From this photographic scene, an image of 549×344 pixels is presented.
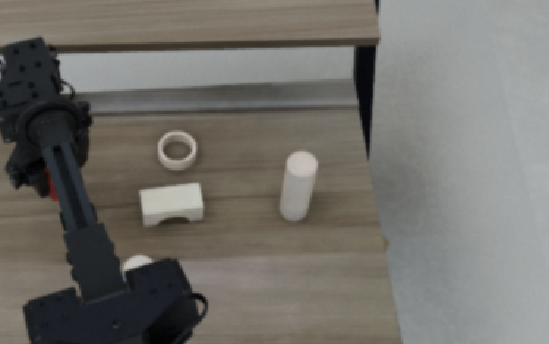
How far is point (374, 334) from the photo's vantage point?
34.94 inches

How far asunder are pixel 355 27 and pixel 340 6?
29 millimetres

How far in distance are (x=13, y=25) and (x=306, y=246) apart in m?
0.36

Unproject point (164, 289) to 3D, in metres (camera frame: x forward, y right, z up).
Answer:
(0.545, -0.066, -0.070)

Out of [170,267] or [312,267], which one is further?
[312,267]

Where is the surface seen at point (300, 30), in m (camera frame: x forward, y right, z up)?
(0.910, 0.025, 0.139)

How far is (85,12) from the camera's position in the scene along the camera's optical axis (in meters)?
0.90

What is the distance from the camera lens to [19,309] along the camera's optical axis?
0.87 metres

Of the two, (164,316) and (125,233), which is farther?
(125,233)

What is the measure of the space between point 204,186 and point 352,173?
0.516 ft

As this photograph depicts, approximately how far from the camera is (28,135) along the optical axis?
67.1cm

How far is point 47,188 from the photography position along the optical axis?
84.9 centimetres

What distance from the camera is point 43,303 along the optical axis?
0.55 metres

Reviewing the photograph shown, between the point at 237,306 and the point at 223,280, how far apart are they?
0.103ft

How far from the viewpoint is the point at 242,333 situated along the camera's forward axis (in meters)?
0.88

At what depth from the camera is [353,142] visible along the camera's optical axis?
1.00m

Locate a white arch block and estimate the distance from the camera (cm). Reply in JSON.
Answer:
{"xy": [177, 204], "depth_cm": 91.1}

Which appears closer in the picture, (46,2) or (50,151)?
(50,151)
